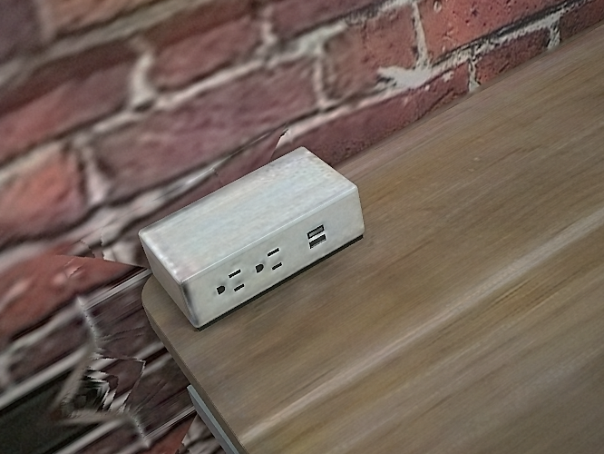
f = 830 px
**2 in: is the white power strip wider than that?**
yes

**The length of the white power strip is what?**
approximately 5.7 in

